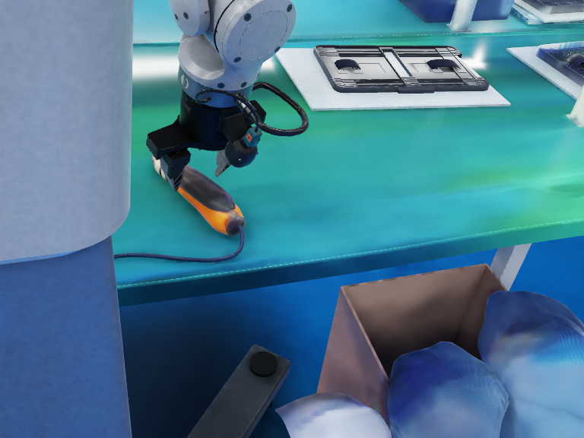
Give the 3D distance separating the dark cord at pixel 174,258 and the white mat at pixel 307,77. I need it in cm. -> 48.8
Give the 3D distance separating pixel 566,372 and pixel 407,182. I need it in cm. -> 37.7
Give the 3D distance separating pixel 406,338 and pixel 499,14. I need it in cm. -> 72.8
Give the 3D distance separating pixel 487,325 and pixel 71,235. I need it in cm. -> 84.8
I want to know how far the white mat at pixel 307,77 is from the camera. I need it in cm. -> 105.8
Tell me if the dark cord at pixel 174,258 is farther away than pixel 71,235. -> yes
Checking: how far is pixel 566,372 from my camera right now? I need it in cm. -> 92.7
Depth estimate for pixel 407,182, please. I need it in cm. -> 86.0
